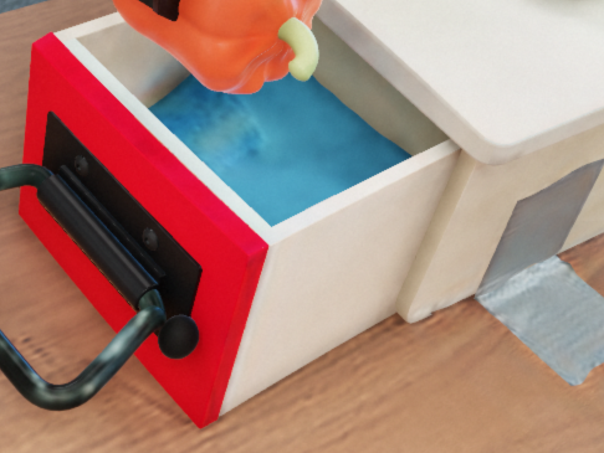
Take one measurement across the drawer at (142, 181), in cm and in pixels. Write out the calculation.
Real span ≈ 14.4 cm
Edge pixels: (28, 78), (329, 351)
Apparent span = √((329 - 28)² + (351 - 78)²) = 406 px
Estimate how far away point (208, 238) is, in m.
0.36
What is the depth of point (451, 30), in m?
0.41
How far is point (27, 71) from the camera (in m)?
0.53
